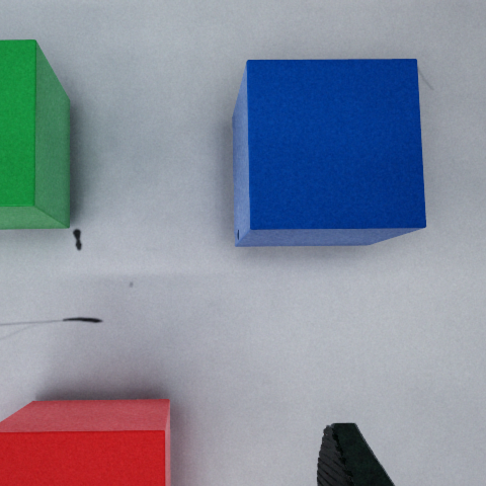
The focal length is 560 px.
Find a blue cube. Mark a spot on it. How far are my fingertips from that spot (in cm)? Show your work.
Where the fingertips would meet: pixel (138, 458), depth ~ 11.5 cm
Blue cube: pixel (335, 175), depth ~ 15.5 cm
Ahead = object depth - fingertip depth = 15.5 - 11.5 = 4.0 cm
Right of the fingertips ~ 5.1 cm
Down from the fingertips ~ -6.3 cm
Distance = sqrt(ahead**2 + right**2 + down**2) = sqrt(4.0**2 + 5.1**2 + (-6.3)**2) = 9.0 cm
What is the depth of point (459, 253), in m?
0.205
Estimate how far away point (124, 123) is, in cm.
20.9
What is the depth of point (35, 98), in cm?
15.9
